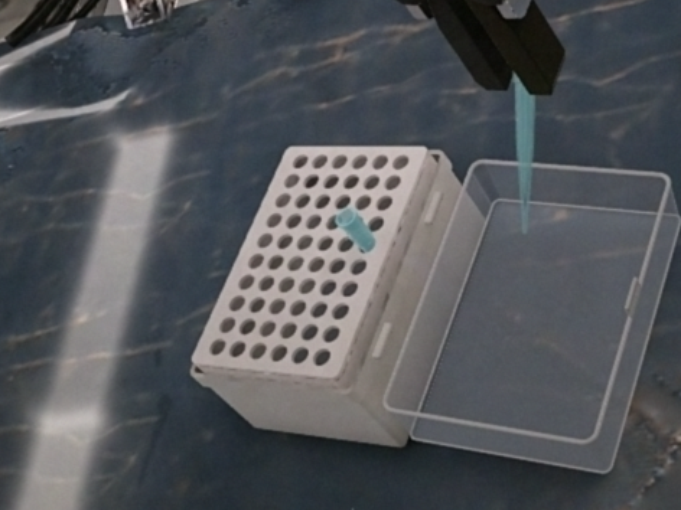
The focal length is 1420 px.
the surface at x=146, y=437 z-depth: 66 cm.
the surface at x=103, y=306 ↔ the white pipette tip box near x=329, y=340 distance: 15 cm.
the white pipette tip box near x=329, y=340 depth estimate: 64 cm.
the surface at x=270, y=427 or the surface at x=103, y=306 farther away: The surface at x=103, y=306.
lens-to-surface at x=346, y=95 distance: 73 cm.
